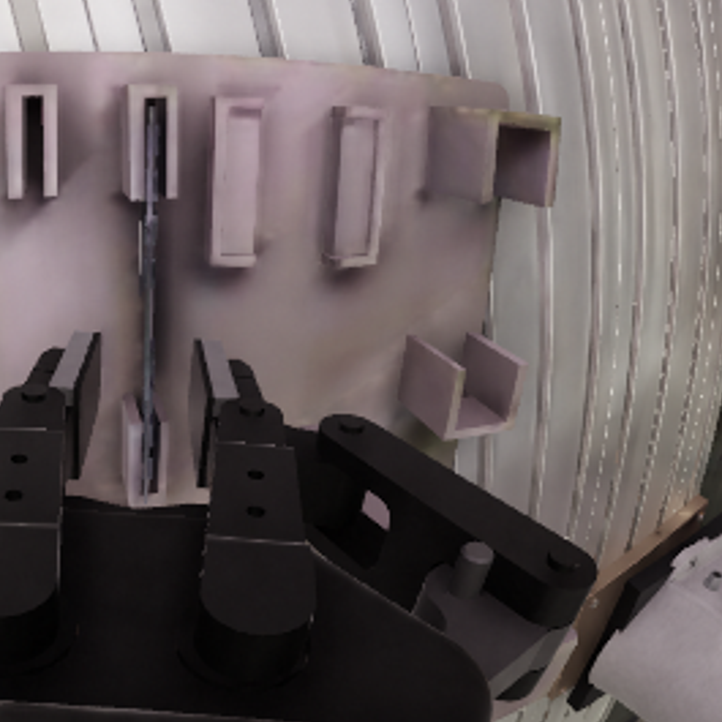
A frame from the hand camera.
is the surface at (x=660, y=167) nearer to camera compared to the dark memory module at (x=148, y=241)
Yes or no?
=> No
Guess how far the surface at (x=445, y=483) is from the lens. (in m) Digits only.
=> 0.102
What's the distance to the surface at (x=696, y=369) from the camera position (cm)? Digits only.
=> 41.8
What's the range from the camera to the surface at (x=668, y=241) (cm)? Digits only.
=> 34.5
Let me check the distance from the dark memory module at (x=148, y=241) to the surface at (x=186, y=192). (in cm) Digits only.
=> 3.6
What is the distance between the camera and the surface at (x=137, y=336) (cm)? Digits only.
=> 20.5
